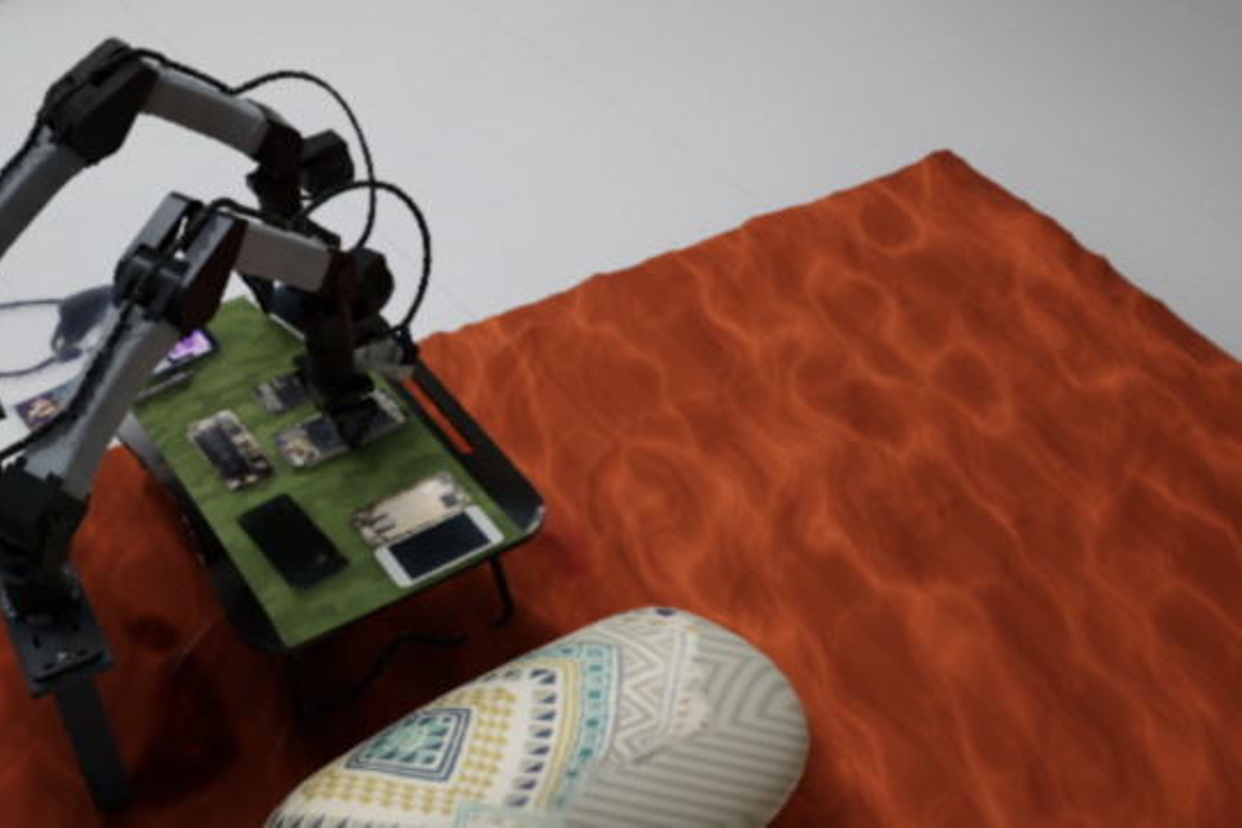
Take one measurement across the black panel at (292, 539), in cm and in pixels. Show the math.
Actual size ≈ 7.4 cm
Edges: (268, 560), (315, 522)
Size in the image = sqrt((315 - 268)^2 + (560 - 522)^2) = 60 px
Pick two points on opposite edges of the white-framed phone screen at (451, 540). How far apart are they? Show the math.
Actual size ≈ 13.8 cm
Edges: (386, 571), (489, 522)
Size in the image = sqrt((489 - 386)^2 + (571 - 522)^2) = 114 px
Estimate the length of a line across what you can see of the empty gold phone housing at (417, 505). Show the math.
Actual size ≈ 13.7 cm
Edges: (359, 533), (459, 486)
Size in the image = sqrt((459 - 359)^2 + (533 - 486)^2) = 110 px
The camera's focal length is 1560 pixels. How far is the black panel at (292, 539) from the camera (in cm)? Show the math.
Distance from the camera = focal length * actual size / size in the image = 1560 * 7.4 / 60 = 192.4 cm
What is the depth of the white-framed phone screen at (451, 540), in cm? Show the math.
Distance from the camera = focal length * actual size / size in the image = 1560 * 13.8 / 114 = 188.8 cm
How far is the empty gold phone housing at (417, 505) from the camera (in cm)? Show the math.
Distance from the camera = focal length * actual size / size in the image = 1560 * 13.7 / 110 = 194.3 cm
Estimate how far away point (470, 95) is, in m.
3.153
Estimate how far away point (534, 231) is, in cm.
280.3
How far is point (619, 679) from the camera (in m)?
1.735
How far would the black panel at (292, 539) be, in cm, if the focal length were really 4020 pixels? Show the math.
Distance from the camera = focal length * actual size / size in the image = 4020 * 7.4 / 60 = 495.8 cm
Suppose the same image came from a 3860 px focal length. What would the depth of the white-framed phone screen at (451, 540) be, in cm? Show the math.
Distance from the camera = focal length * actual size / size in the image = 3860 * 13.8 / 114 = 467.3 cm
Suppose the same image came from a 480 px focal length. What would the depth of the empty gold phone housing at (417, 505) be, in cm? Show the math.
Distance from the camera = focal length * actual size / size in the image = 480 * 13.7 / 110 = 59.8 cm
